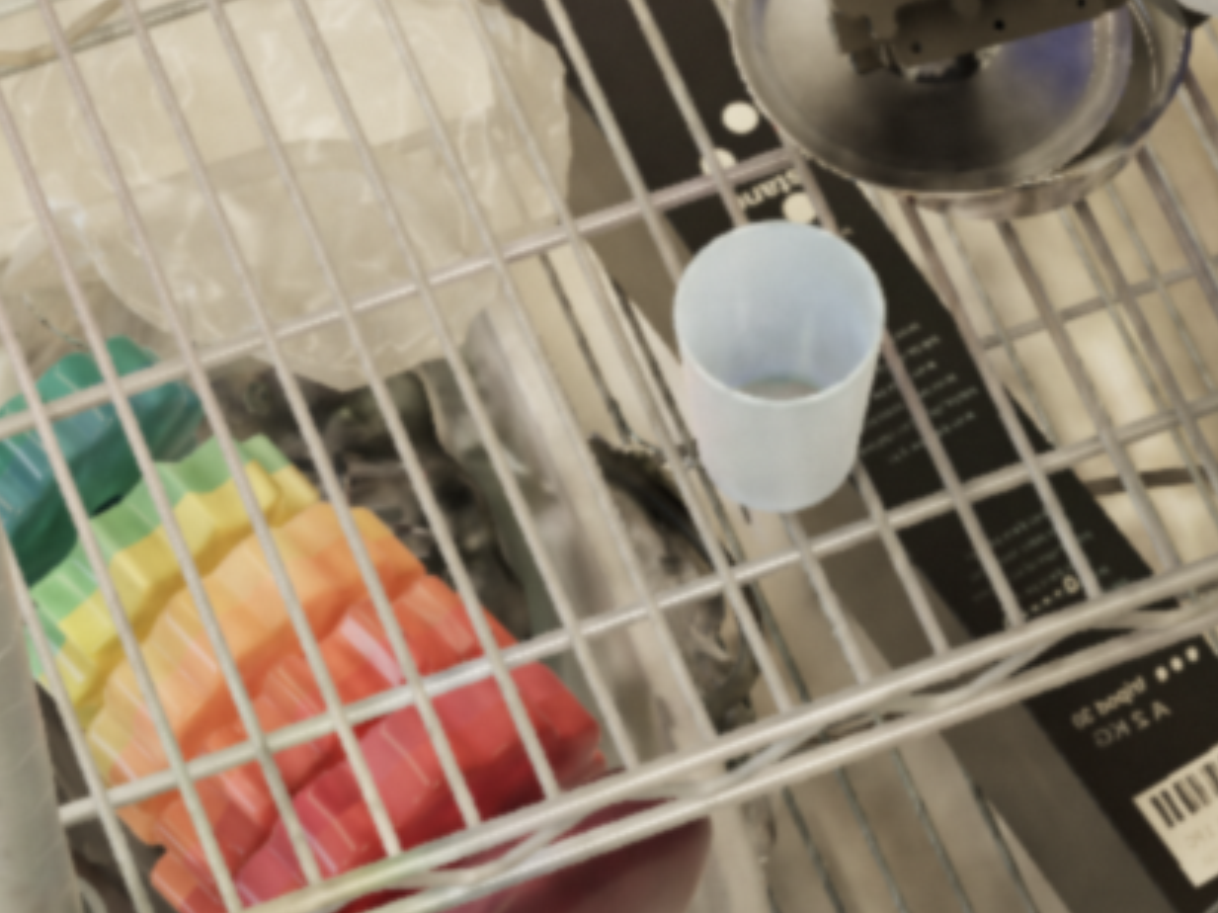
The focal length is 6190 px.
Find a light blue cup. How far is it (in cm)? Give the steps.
Position in the image: (783, 345)
Opposite edges: (679, 346), (870, 384)
Span in pixels = sqrt((870 - 679)**2 + (384 - 346)**2) = 195 px
Physical span ~ 4.6 cm
Depth = focal length * physical span / span in pixels = 6190 * 4.6 / 195 = 146.0 cm
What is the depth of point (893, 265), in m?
2.070
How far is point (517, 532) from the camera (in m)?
2.086
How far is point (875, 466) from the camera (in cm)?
203.3
